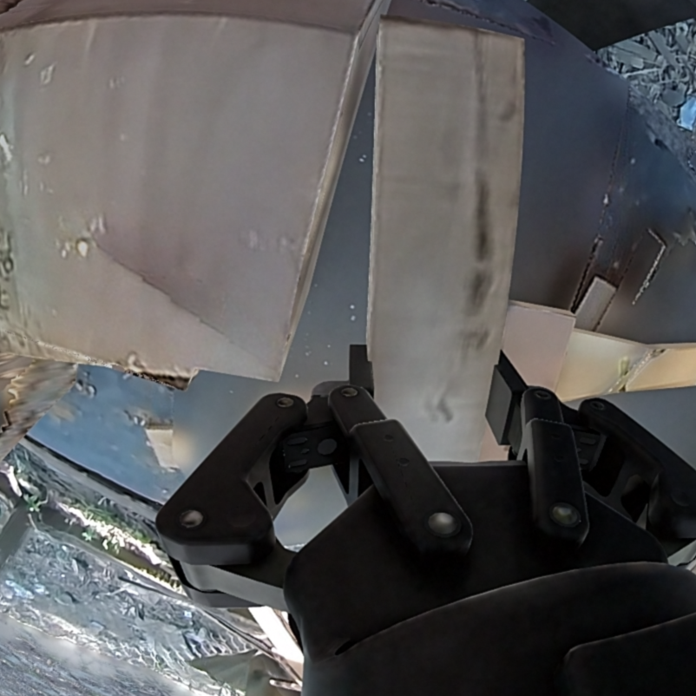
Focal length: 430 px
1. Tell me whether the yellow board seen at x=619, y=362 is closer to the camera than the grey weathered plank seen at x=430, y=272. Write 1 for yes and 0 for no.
0
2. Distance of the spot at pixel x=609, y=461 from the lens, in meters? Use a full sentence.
Seen from the camera, the spot at pixel x=609, y=461 lies at a depth of 0.116 meters.
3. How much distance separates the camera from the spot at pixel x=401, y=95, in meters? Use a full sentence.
The spot at pixel x=401, y=95 lies at roughly 0.114 meters from the camera.
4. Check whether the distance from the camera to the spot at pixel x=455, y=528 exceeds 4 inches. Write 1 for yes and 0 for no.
0
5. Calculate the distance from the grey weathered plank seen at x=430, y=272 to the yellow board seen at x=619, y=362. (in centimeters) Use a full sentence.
A string stretched from the grey weathered plank seen at x=430, y=272 to the yellow board seen at x=619, y=362 would measure 33.2 centimeters.
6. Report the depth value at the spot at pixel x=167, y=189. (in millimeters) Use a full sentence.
The range from the camera to the spot at pixel x=167, y=189 is 168 millimeters.
